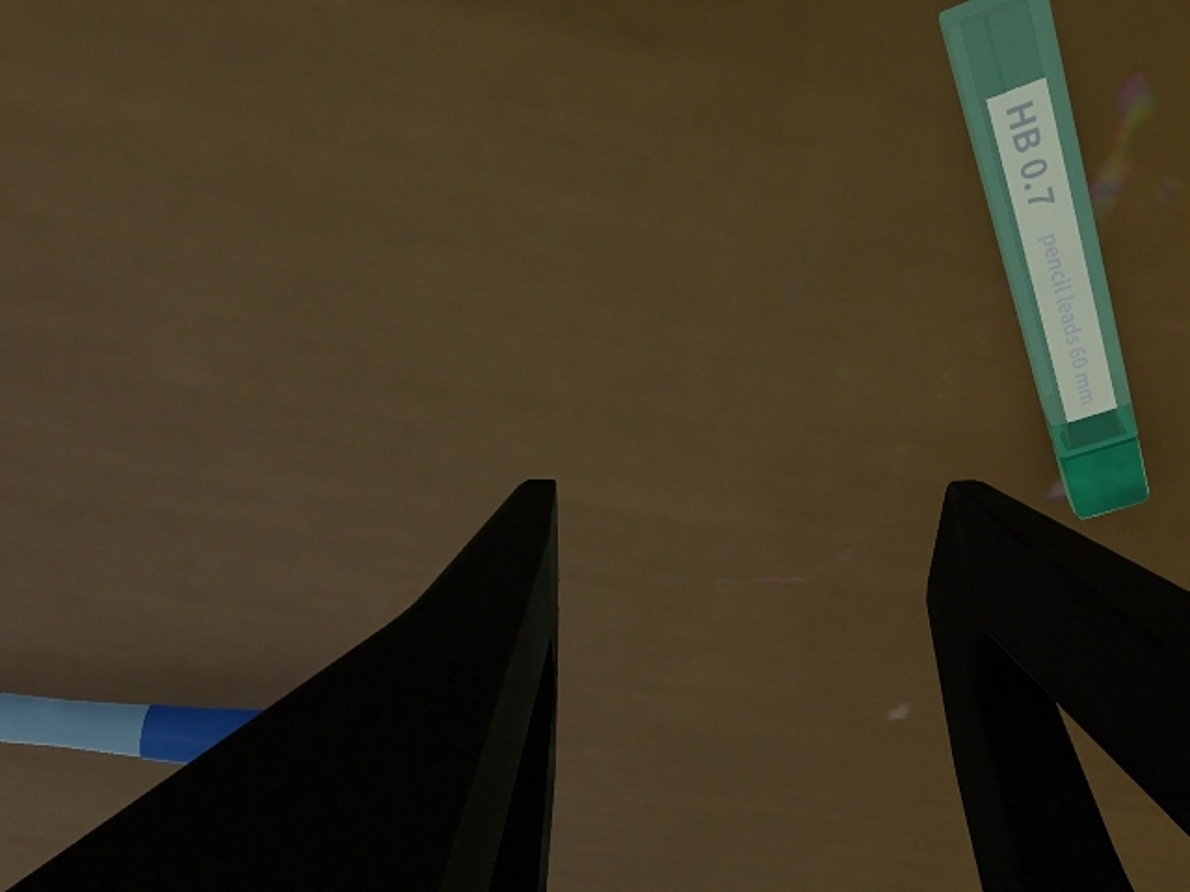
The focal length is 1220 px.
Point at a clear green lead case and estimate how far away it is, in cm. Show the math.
Pixel: (1055, 294)
Opposite edges: (997, 234), (1093, 210)
Span in the image = √((1093 - 997)² + (234 - 210)²) = 99 px
True span ≈ 1.1 cm
Depth = focal length × true span / span in the image = 1220 × 1.1 / 99 = 13.6 cm
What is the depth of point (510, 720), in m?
0.070
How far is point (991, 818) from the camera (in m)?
0.098
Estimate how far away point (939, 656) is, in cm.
11.1
